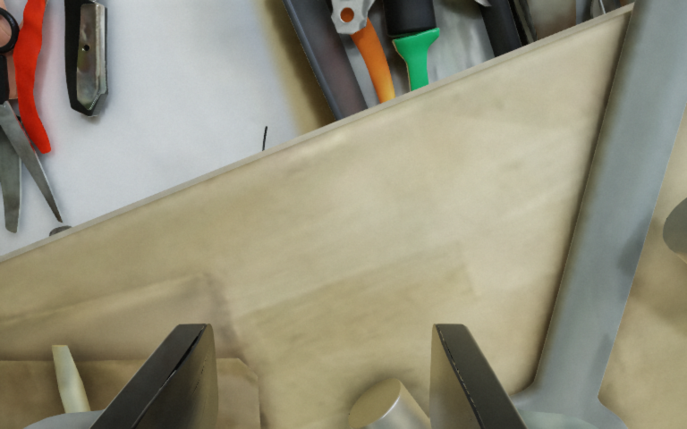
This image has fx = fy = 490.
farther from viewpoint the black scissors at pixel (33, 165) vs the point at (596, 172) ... black scissors at pixel (33, 165)
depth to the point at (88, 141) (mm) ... 333
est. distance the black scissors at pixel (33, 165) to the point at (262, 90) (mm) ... 161
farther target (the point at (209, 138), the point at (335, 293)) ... point at (209, 138)
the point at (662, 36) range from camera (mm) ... 130
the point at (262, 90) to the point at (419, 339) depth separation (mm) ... 161
